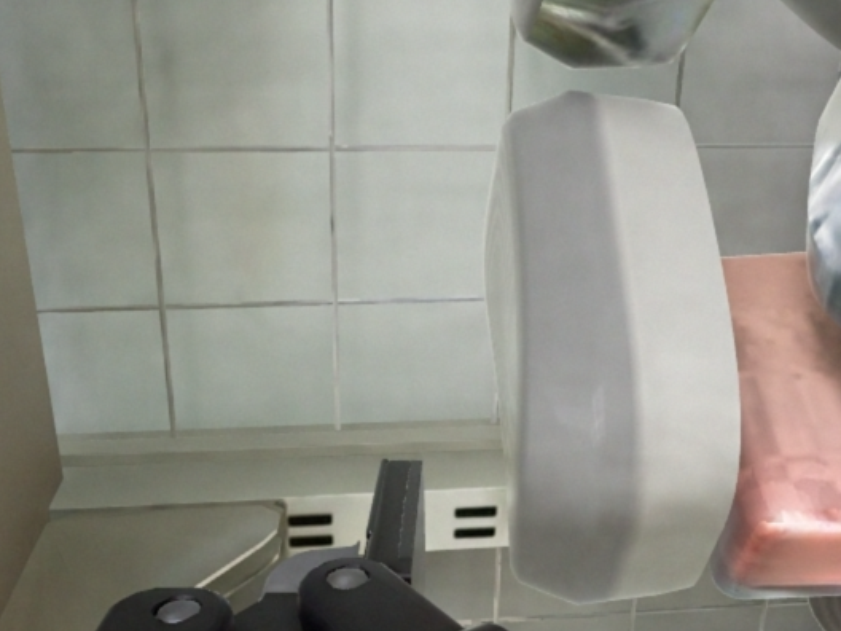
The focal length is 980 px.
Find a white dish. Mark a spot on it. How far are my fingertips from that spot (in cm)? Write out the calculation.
Where the fingertips would meet: pixel (650, 489), depth ≈ 17.1 cm
White dish: pixel (625, 230), depth ≈ 22.7 cm
Ahead = object depth - fingertip depth = 22.7 - 17.1 = 5.6 cm
Right of the fingertips ≈ 0.3 cm
Down from the fingertips ≈ -5.1 cm
Distance = sqrt(ahead^2 + right^2 + down^2) = sqrt(5.6^2 + 0.3^2 + (-5.1)^2) = 7.6 cm
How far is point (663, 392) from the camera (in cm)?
20.1
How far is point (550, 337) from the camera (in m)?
0.212
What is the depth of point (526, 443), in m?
0.204
